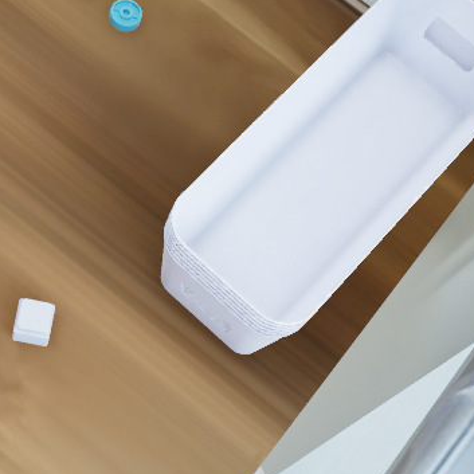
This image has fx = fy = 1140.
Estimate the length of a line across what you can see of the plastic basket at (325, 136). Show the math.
Real span ≈ 9.0 cm
Edge pixels: (289, 87), (415, 201)
Span in pixels = sqrt((415 - 289)^2 + (201 - 87)^2) = 170 px
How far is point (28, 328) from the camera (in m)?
0.620
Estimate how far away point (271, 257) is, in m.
0.652
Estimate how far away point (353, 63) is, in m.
0.681
